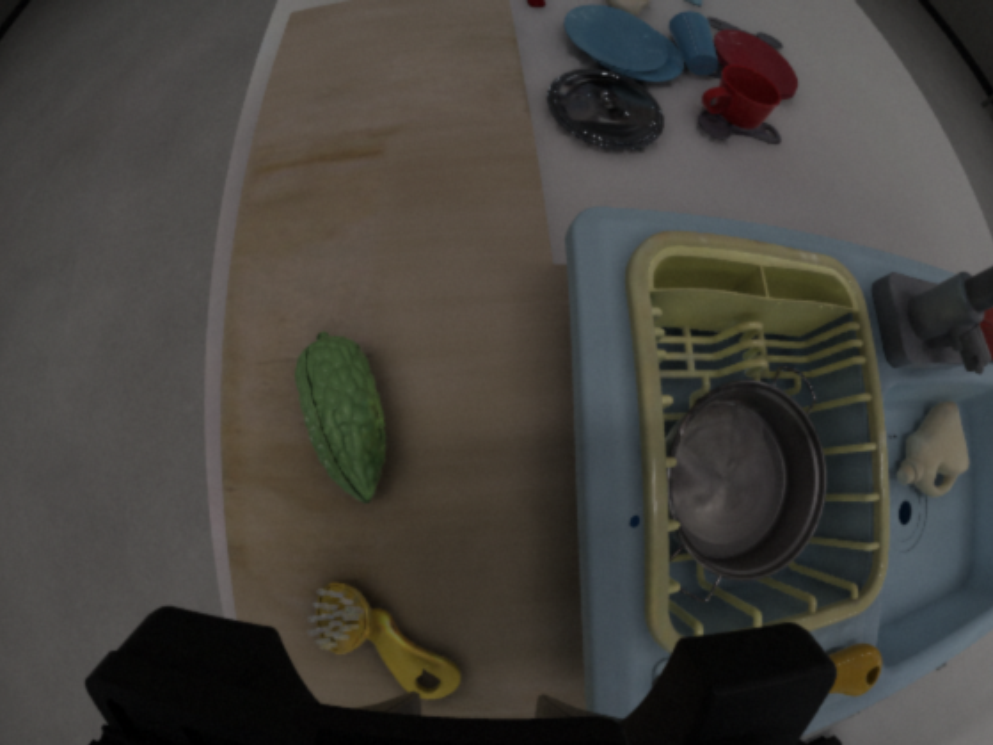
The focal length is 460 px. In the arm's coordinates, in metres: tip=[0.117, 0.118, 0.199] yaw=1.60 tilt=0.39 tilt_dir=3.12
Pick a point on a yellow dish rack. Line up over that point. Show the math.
Yellow dish rack: pixel (725, 276)
Going straight down, the gripper lands at: (477, 612)
Error right in the picture ~ 0.114 m
Error up in the picture ~ 0.176 m
Picture right, in the arm's axes = (cos(yaw), sin(yaw)) = (cos(1.60), sin(1.60)) = (-0.029, 1.000)
Picture up, in the arm's axes = (-sin(yaw), cos(yaw)) = (-1.000, -0.029)
Move = error right * picture right + error up * picture up = 0.114 * (-0.029, 1.000) + 0.176 * (-1.000, -0.029) = (-0.179, 0.109) m
New position = tip + move = (0.117, 0.118) + (-0.179, 0.109) = (-0.062, 0.227) m
Length of the move = sqrt((-0.179)**2 + 0.109**2) = 0.210 m
Lined up before the move (within 0.02 m)? 0.210 >= 0.02, so no
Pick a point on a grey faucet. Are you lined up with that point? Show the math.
Grey faucet: pixel (903, 313)
Going straight down, the gripper lands at: (477, 612)
Error right in the picture ~ 0.221 m
Error up in the picture ~ 0.164 m
Picture right, in the arm's axes = (cos(yaw), sin(yaw)) = (cos(1.60), sin(1.60)) = (-0.029, 1.000)
Picture up, in the arm's axes = (-sin(yaw), cos(yaw)) = (-1.000, -0.029)
Move = error right * picture right + error up * picture up = 0.221 * (-0.029, 1.000) + 0.164 * (-1.000, -0.029) = (-0.170, 0.216) m
New position = tip + move = (0.117, 0.118) + (-0.170, 0.216) = (-0.053, 0.334) m
Length of the move = sqrt((-0.170)**2 + 0.216**2) = 0.275 m
Lined up (within 0.02 m)? 0.275 >= 0.02, so no
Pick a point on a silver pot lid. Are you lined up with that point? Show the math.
Silver pot lid: pixel (576, 96)
Going straight down, the gripper lands at: (477, 612)
Error right in the picture ~ 0.066 m
Error up in the picture ~ 0.370 m
Picture right, in the arm's axes = (cos(yaw), sin(yaw)) = (cos(1.60), sin(1.60)) = (-0.029, 1.000)
Picture up, in the arm's axes = (-sin(yaw), cos(yaw)) = (-1.000, -0.029)
Move = error right * picture right + error up * picture up = 0.066 * (-0.029, 1.000) + 0.370 * (-1.000, -0.029) = (-0.372, 0.055) m
New position = tip + move = (0.117, 0.118) + (-0.372, 0.055) = (-0.255, 0.173) m
Length of the move = sqrt((-0.372)**2 + 0.055**2) = 0.376 m
Lined up (within 0.02 m)? 0.376 >= 0.02, so no
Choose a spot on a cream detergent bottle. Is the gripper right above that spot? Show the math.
Cream detergent bottle: pixel (947, 441)
Going straight down, the gripper lands at: (477, 612)
Error right in the picture ~ 0.336 m
Error up in the picture ~ 0.100 m
Picture right, in the arm's axes = (cos(yaw), sin(yaw)) = (cos(1.60), sin(1.60)) = (-0.029, 1.000)
Picture up, in the arm's axes = (-sin(yaw), cos(yaw)) = (-1.000, -0.029)
Move = error right * picture right + error up * picture up = 0.336 * (-0.029, 1.000) + 0.100 * (-1.000, -0.029) = (-0.110, 0.333) m
New position = tip + move = (0.117, 0.118) + (-0.110, 0.333) = (0.007, 0.451) m
Length of the move = sqrt((-0.110)**2 + 0.333**2) = 0.351 m
Lined up (within 0.02 m)? 0.351 >= 0.02, so no
